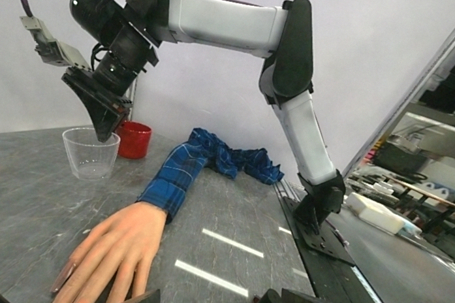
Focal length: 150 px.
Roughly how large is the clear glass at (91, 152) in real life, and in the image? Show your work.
True size ≈ 11.0 cm
Edge pixels: (91, 128), (91, 180)
Size in pixels = 180 − 128 = 52 px
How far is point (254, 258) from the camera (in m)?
0.260
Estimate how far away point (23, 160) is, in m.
0.289
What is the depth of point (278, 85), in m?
0.247
